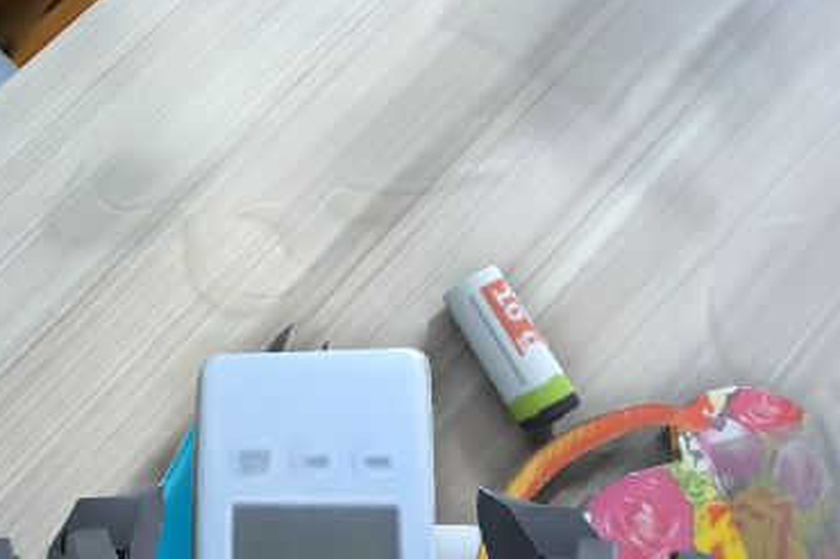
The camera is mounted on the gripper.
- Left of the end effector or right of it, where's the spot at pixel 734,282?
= right
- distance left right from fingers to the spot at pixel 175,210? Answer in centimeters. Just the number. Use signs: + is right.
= -3.6
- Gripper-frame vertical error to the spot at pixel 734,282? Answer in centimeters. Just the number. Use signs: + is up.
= 3.9
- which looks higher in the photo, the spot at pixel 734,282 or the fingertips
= the spot at pixel 734,282
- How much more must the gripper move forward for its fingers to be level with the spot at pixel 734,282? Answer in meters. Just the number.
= 0.049
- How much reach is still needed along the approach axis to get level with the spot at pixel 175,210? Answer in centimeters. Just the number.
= 5.5
